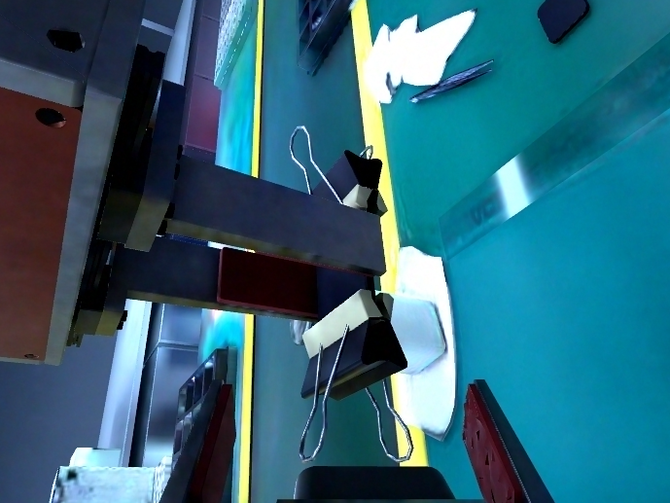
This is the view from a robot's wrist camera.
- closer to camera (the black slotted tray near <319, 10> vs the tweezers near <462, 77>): tweezers
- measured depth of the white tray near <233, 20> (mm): 1532
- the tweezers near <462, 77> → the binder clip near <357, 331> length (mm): 398
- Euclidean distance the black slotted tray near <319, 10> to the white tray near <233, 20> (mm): 801
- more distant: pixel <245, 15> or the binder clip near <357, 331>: pixel <245, 15>
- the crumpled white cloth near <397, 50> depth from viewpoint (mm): 605
